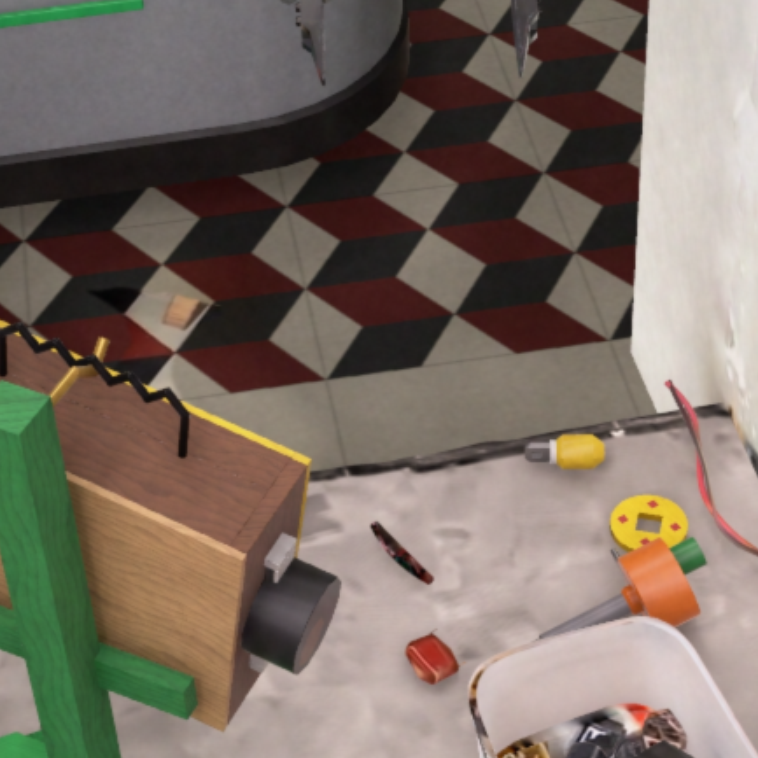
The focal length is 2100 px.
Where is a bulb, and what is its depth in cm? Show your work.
Position in the image: (575, 445)
Edge pixels: (525, 451), (603, 451)
Size in the image = 603 − 525 = 78 px
Actual size ≈ 4.6 cm
Distance from the camera = focal length × actual size / size in the image = 2100 × 4.6 / 78 = 123.8 cm
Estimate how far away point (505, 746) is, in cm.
108.3
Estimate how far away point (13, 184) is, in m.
1.563
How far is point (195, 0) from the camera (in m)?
1.489
